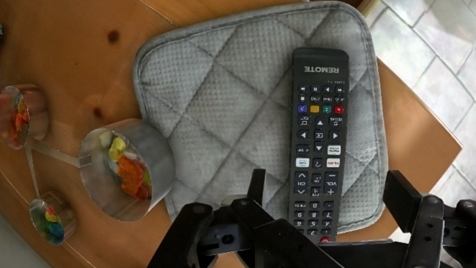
Question: Measure how far the metal cup @ <12, 94> is from the gripper's fingertips. Measure in centimetres. Return JSON.
Answer: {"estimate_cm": 35.2}

Question: Is the black remote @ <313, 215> less than 5 cm from the gripper's fingertips? Return JSON.
Answer: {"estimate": false}

Question: How much should the claw move across and up or down to aim at the small metal cup @ <60, 202> in centimetres? Return JSON. Count right and down as positive.
Answer: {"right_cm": -28.0, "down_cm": 7.1}

Question: Teleop check — nudging the hand 3 cm forward, would it still be short of the largest metal measuring cup @ <161, 151>? Return JSON.
Answer: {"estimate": true}

Question: What distance along the pointing axis separates the jaws from the small metal cup @ <60, 202> in centimetres? Return JSON.
Answer: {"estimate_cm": 5.1}

